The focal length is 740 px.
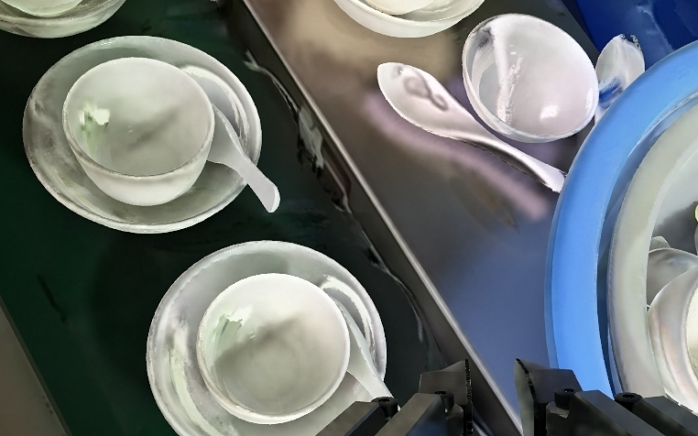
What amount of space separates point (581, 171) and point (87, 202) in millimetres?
254

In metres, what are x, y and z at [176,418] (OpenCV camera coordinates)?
(-0.078, 0.091, 0.343)

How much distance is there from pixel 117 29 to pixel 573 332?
1.107 feet

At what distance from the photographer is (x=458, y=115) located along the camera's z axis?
0.45 m

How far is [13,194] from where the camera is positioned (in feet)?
1.39

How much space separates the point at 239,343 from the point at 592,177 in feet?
0.66

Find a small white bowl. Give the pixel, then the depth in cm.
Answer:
[531, 70], 47.0 cm

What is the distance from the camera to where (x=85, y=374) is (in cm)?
39.1

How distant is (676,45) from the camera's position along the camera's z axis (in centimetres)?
145.2

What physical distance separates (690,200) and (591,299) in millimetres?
163

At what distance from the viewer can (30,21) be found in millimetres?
414

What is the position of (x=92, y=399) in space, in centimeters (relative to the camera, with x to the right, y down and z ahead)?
(-12.9, 9.2, 38.6)

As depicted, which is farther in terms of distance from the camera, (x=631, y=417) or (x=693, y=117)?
(x=693, y=117)

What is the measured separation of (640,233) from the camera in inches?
12.93

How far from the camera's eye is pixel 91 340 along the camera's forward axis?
0.40 metres

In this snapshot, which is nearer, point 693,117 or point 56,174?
point 693,117

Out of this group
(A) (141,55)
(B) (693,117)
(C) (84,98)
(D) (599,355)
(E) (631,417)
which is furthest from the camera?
(A) (141,55)

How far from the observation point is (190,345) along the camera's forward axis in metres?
0.39
